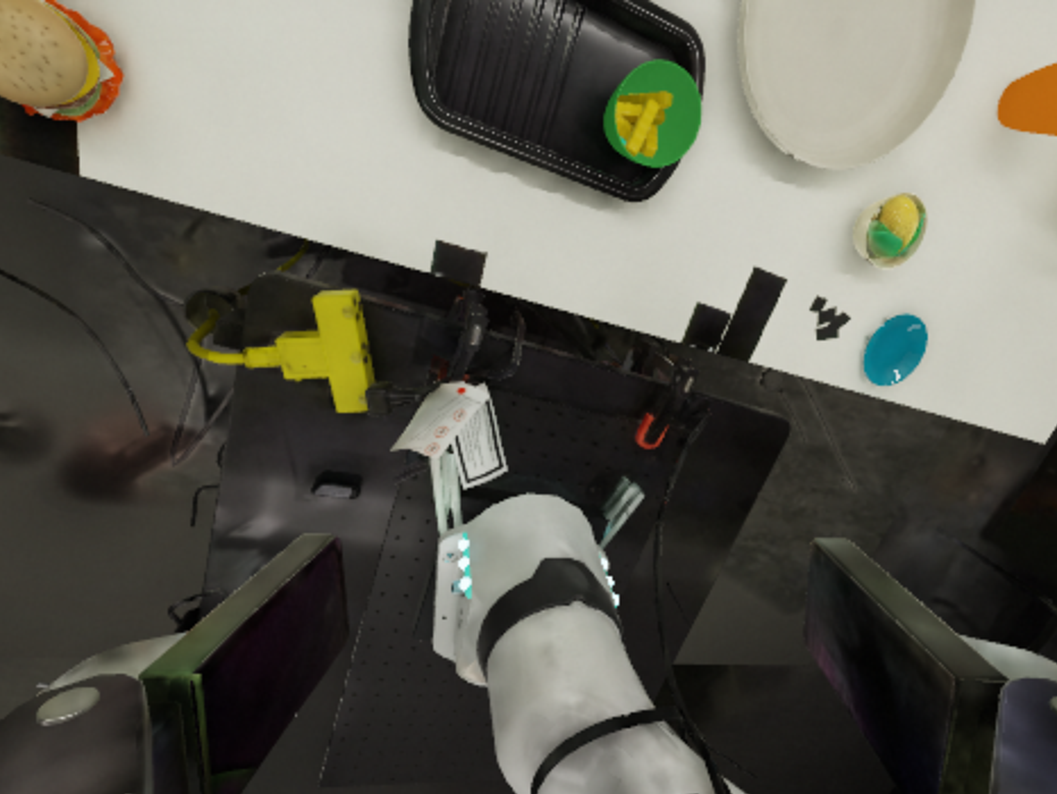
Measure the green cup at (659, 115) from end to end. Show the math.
Physical size ≈ 8.1 cm
Opposite edges: (617, 87), (695, 140)
Apparent size = √((695 − 617)² + (140 − 87)²) = 94 px
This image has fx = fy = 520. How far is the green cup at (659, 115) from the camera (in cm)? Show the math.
Depth = focal length × physical size / apparent size = 520 × 8.1 / 94 = 44.8 cm
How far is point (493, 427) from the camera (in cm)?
51.0
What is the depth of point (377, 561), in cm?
58.0
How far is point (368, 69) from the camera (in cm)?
43.5
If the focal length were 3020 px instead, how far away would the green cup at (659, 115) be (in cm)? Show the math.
Depth = focal length × physical size / apparent size = 3020 × 8.1 / 94 = 260.2 cm
